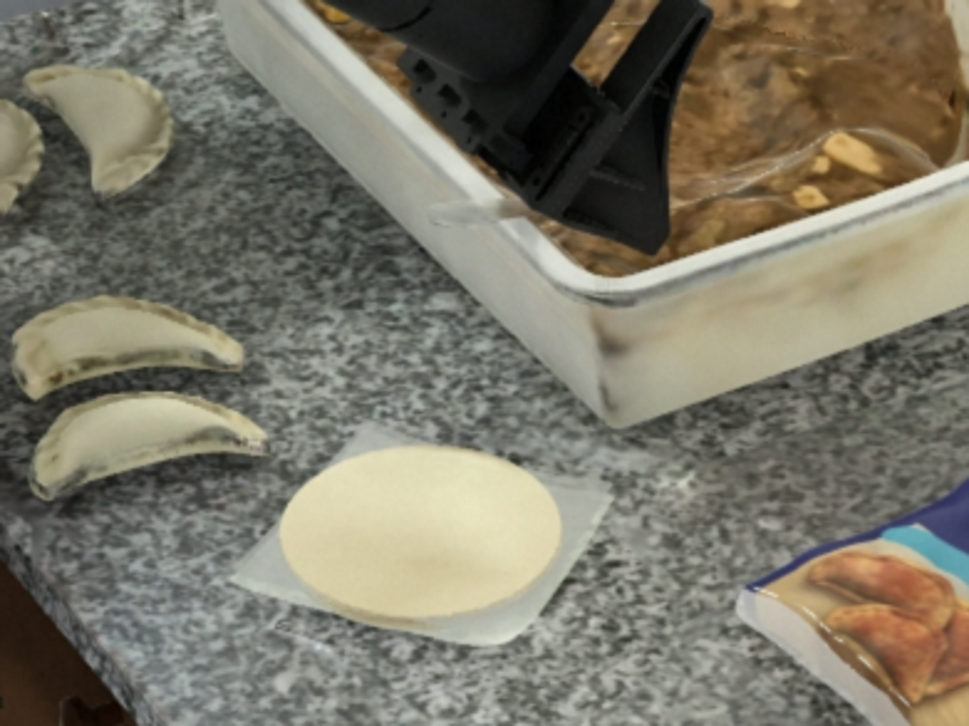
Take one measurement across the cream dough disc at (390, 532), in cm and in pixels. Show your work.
True size ~ 11.9 cm
Endpoints: (280, 532), (562, 532)
Apparent size = 562 - 280 = 282 px
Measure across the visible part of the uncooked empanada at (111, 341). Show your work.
True size ~ 9.0 cm
Endpoints: (12, 356), (212, 326)
Apparent size = sqrt((212 - 12)**2 + (356 - 326)**2) = 202 px
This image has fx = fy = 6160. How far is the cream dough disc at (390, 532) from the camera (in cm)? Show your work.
Depth = focal length * true size / apparent size = 6160 * 11.9 / 282 = 259.9 cm
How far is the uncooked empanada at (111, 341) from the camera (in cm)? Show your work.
Depth = focal length * true size / apparent size = 6160 * 9.0 / 202 = 274.5 cm
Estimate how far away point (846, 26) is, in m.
2.843
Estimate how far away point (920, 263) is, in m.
2.710
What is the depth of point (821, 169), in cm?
273.6
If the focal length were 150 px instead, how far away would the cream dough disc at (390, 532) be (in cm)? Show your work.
Depth = focal length * true size / apparent size = 150 * 11.9 / 282 = 6.3 cm
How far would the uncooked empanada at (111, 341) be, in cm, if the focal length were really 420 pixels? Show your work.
Depth = focal length * true size / apparent size = 420 * 9.0 / 202 = 18.7 cm
